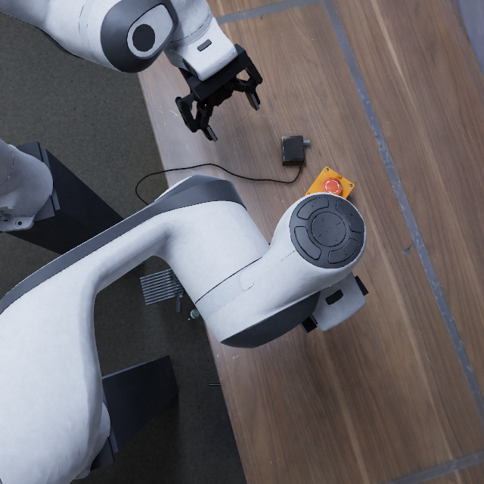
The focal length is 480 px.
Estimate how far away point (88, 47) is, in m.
0.597
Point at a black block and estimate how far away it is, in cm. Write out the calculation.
Pixel: (293, 149)
Edges: (295, 135), (295, 165)
Size in the image = 165 - 135 = 30 px
True size: about 6.2 cm
Distance from the camera = focal length * true size / size in the image = 480 * 6.2 / 30 = 99.2 cm
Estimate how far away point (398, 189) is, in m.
1.016
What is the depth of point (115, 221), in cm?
152.2
